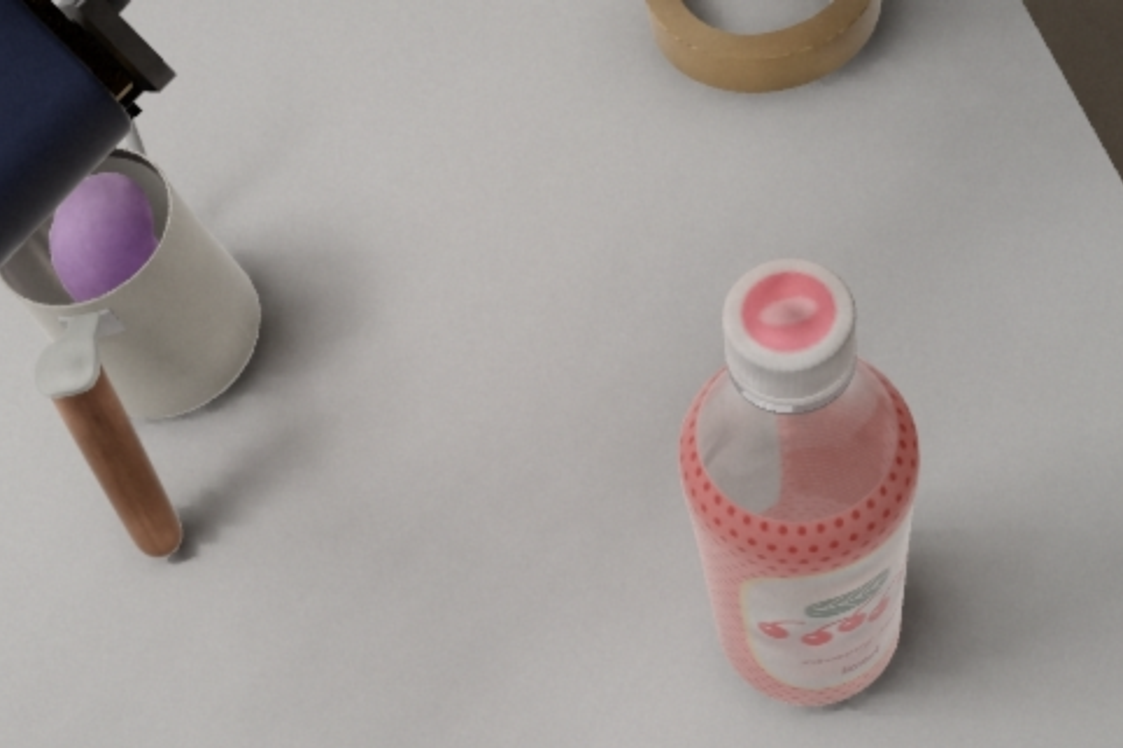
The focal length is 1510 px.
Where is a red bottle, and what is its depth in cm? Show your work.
Location: (788, 471)
Endpoints: (697, 540), (910, 524)
Size in the image = √((910 − 697)² + (540 − 524)²) = 214 px
Actual size ≈ 5.8 cm
Distance = focal length × actual size / size in the image = 1510 × 5.8 / 214 = 40.9 cm
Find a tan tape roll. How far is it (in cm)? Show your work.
Location: (723, 66)
Endpoints: (659, 46), (861, 46)
Size in the image = 861 − 659 = 202 px
Actual size ≈ 8.5 cm
Distance = focal length × actual size / size in the image = 1510 × 8.5 / 202 = 63.5 cm
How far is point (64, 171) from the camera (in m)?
0.352
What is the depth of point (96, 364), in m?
0.526
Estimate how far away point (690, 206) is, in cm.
61.9
